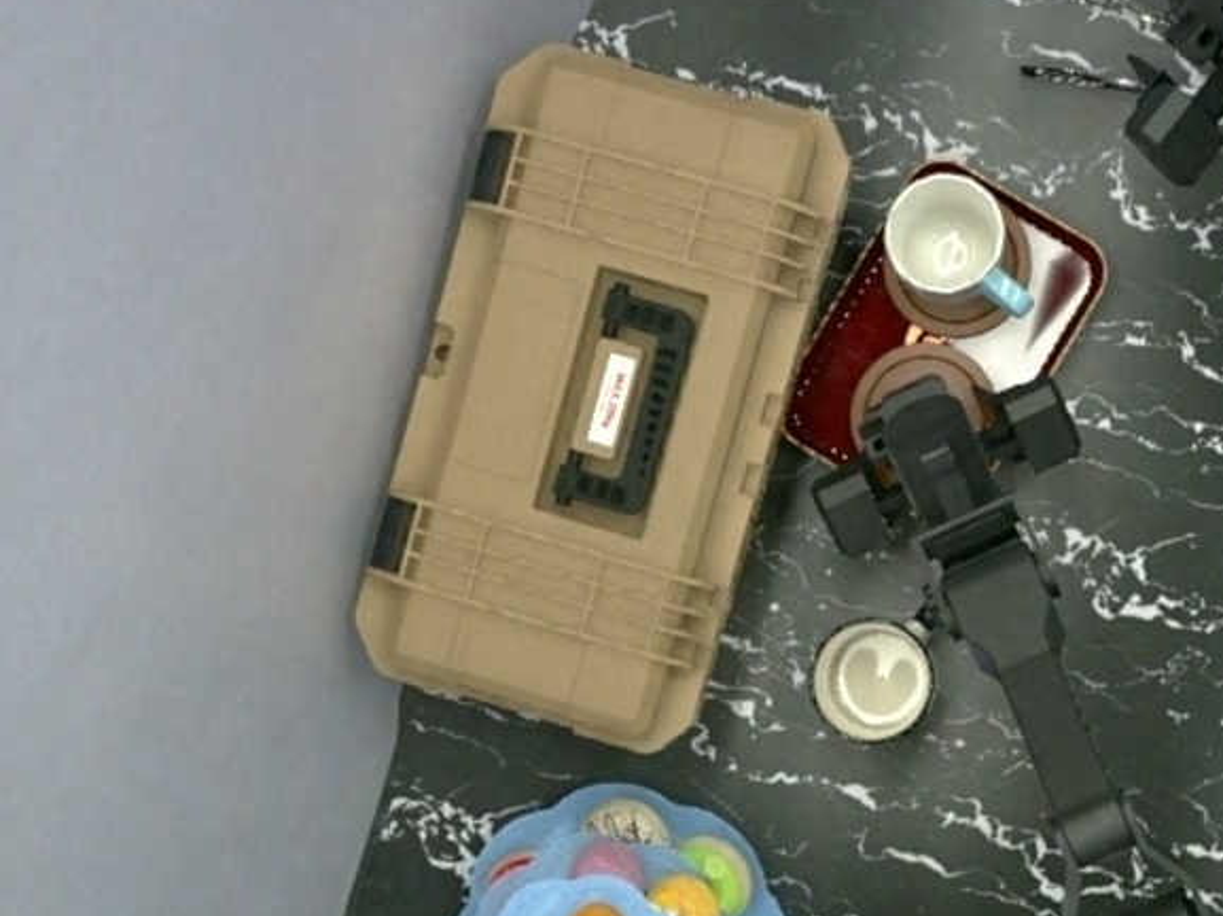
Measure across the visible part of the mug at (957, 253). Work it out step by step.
Physical size ≈ 7.6 cm
Opposite edges: (900, 276), (1004, 236)
Apparent size = √((1004 − 900)² + (276 − 236)²) = 111 px
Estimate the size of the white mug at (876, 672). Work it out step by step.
Physical size ≈ 9.0 cm
Opposite edges: (863, 617), (892, 740)
Apparent size = √((892 − 863)² + (740 − 617)²) = 126 px
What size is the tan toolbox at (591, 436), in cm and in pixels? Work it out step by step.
Physical size ≈ 43.3 cm
Opposite edges: (517, 712), (687, 82)
Apparent size = √((687 − 517)² + (712 − 82)²) = 653 px
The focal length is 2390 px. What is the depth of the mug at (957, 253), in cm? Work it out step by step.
Distance from the camera = focal length × physical size ÷ apparent size = 2390 × 7.6 ÷ 111 = 163.6 cm
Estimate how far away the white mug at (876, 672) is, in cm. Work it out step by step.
Distance from the camera = focal length × physical size ÷ apparent size = 2390 × 9.0 ÷ 126 = 170.7 cm
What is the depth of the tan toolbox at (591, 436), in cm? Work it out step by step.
Distance from the camera = focal length × physical size ÷ apparent size = 2390 × 43.3 ÷ 653 = 158.5 cm
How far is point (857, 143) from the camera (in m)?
1.79
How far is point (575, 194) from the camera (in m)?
1.59
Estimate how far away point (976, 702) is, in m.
1.80
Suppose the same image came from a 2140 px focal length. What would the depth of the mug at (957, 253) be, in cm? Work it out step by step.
Distance from the camera = focal length × physical size ÷ apparent size = 2140 × 7.6 ÷ 111 = 146.5 cm
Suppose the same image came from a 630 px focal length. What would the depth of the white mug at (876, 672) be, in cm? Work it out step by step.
Distance from the camera = focal length × physical size ÷ apparent size = 630 × 9.0 ÷ 126 = 45.0 cm
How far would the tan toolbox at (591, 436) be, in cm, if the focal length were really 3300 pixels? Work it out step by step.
Distance from the camera = focal length × physical size ÷ apparent size = 3300 × 43.3 ÷ 653 = 218.8 cm
